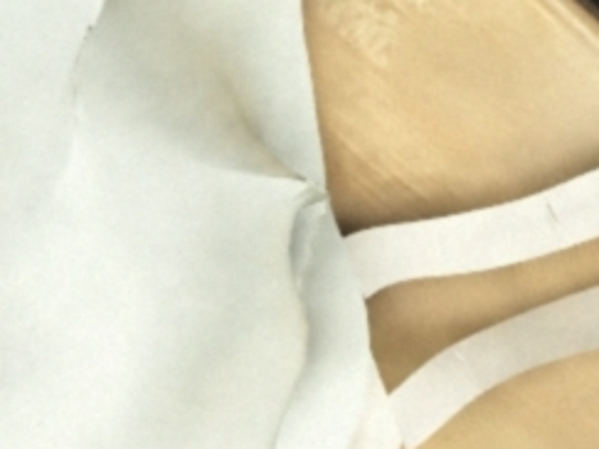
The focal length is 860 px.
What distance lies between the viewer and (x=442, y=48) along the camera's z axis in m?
0.274

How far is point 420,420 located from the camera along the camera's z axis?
300 millimetres

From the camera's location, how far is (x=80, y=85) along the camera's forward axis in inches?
8.18

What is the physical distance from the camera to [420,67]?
10.96 inches

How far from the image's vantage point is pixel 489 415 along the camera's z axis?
1.132 ft

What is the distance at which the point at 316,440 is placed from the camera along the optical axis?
0.298m

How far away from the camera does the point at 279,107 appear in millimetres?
284

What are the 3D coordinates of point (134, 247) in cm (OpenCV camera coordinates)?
(-4.1, 0.6, 21.6)

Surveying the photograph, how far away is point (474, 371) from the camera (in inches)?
12.09

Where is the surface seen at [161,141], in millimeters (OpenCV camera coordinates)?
(-34, -20, 218)

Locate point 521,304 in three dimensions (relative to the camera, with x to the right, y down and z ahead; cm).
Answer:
(8.3, 3.0, 31.7)

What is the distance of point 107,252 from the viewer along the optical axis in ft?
0.702
